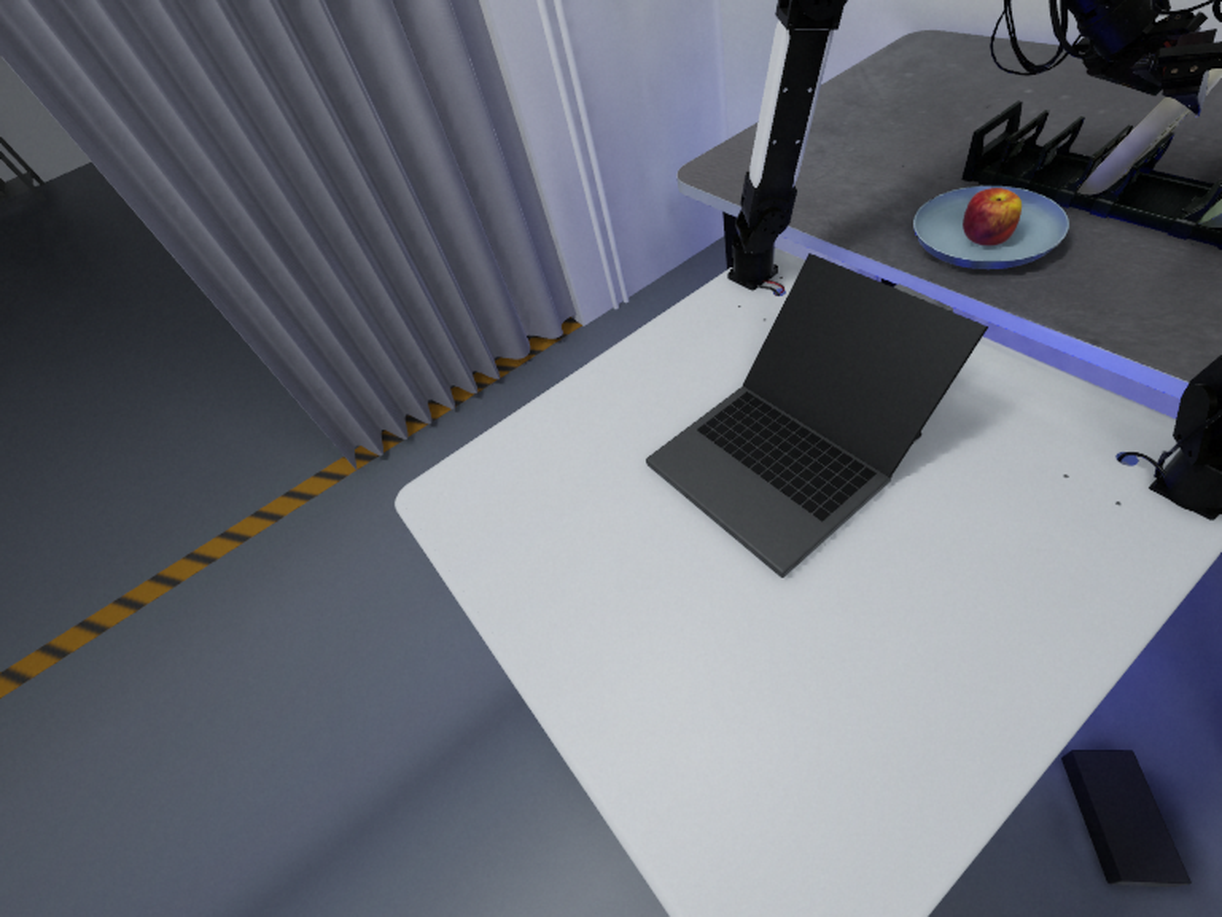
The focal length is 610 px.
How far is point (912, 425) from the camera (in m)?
0.646
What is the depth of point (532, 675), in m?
0.614
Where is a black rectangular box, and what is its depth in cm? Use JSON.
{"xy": [1133, 847], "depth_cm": 96.6}
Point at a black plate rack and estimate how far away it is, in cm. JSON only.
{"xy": [1170, 212], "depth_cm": 84.4}
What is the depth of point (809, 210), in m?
1.041
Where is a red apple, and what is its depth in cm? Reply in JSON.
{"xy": [996, 218], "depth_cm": 84.3}
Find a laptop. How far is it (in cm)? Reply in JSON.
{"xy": [758, 465], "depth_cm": 70.6}
